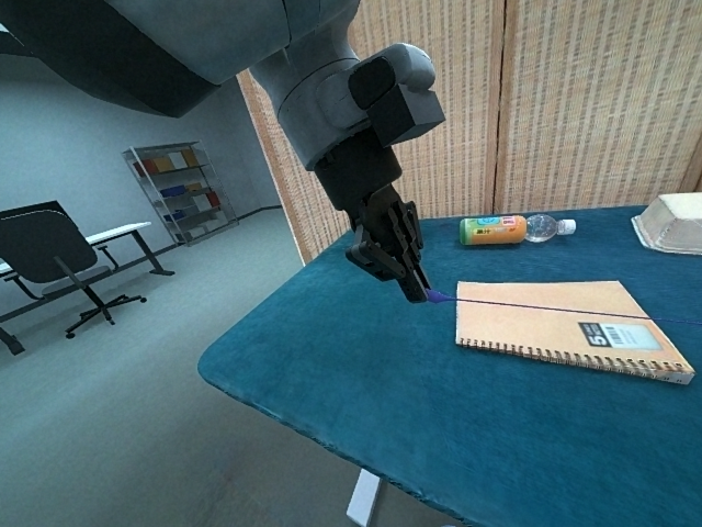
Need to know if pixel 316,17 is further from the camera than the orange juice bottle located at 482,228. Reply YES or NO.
NO.
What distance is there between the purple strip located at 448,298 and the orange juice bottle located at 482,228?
0.352m.
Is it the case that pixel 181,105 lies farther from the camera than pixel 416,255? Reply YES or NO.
NO.
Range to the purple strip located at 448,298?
0.241m.
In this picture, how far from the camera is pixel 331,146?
0.188m.
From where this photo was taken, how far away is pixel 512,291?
0.370m.
